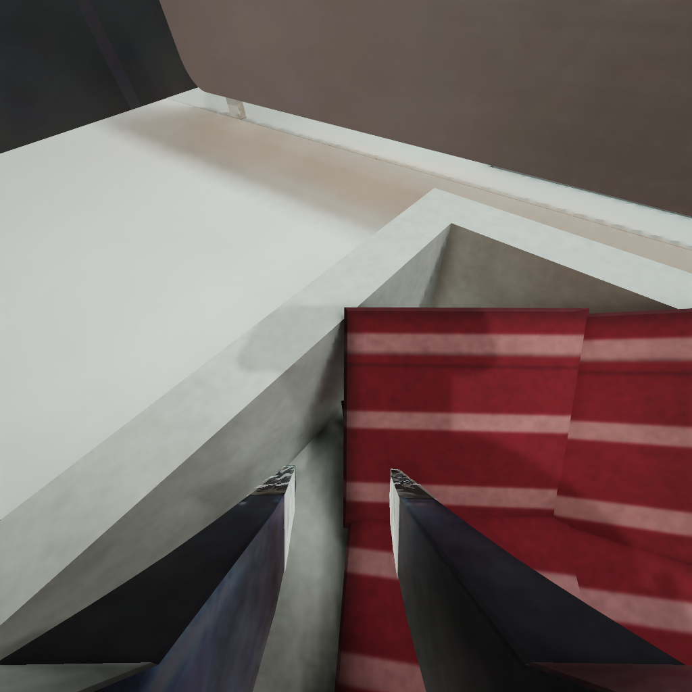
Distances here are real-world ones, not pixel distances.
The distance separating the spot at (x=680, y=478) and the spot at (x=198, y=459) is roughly 13.8 centimetres.
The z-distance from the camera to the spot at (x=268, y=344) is 9.7 centimetres.
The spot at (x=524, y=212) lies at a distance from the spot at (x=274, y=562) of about 28.5 centimetres.
